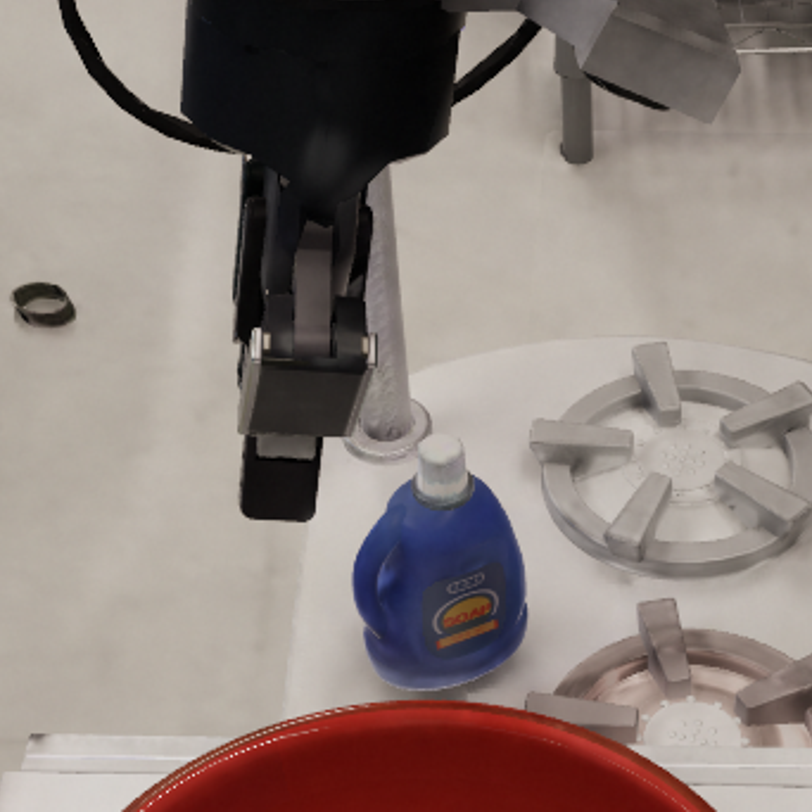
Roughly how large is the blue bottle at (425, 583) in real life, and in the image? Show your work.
True size ≈ 7.5 cm
Edge pixels: (354, 600), (524, 560)
Size in pixels = sqrt((524 - 354)^2 + (600 - 560)^2) = 175 px
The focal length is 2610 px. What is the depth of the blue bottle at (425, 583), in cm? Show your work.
Distance from the camera = focal length * true size / size in pixels = 2610 * 7.5 / 175 = 111.9 cm
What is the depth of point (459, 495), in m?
1.082
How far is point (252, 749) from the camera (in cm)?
56.5
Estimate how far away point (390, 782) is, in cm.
57.5
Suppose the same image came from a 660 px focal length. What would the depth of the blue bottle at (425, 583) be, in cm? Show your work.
Distance from the camera = focal length * true size / size in pixels = 660 * 7.5 / 175 = 28.3 cm
